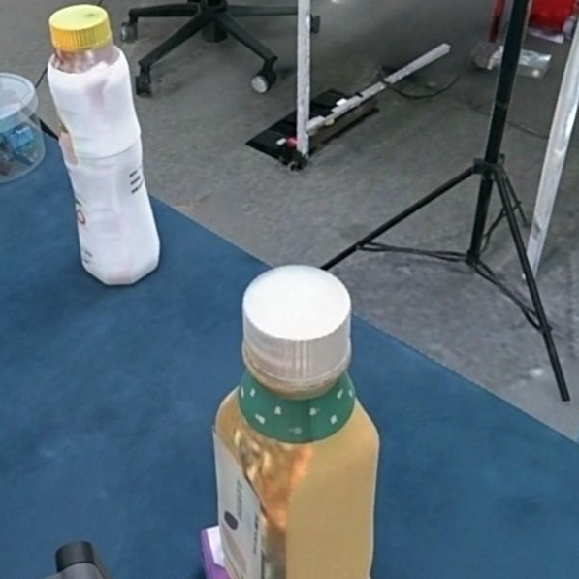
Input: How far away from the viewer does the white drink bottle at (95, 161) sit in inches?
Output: 21.9 in.
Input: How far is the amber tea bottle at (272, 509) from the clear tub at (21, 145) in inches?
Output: 21.0 in.
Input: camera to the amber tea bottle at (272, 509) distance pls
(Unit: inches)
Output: 12.5 in.
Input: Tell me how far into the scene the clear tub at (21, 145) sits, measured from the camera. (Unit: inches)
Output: 28.9 in.
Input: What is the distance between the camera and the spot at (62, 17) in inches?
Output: 20.1 in.
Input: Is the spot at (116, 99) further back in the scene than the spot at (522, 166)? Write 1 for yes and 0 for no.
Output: 0
